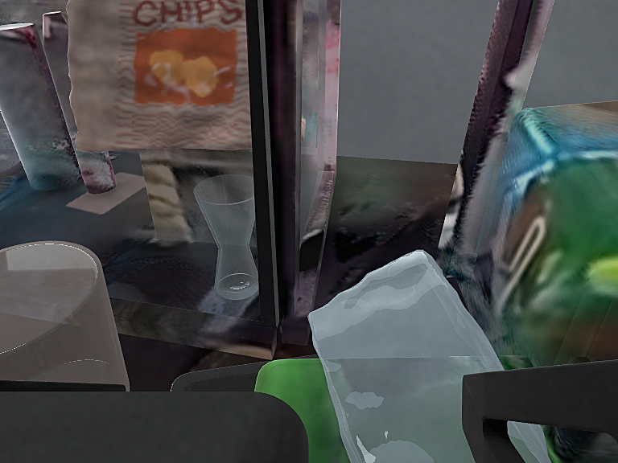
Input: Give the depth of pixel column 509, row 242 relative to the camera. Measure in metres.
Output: around 0.27 metres
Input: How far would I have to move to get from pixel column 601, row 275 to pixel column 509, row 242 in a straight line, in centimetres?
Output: around 8 centimetres
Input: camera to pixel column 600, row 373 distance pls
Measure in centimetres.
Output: around 7 centimetres
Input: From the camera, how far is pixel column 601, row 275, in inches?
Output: around 7 inches
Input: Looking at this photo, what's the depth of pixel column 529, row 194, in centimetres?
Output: around 25 centimetres
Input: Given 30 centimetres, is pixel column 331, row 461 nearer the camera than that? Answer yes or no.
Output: yes
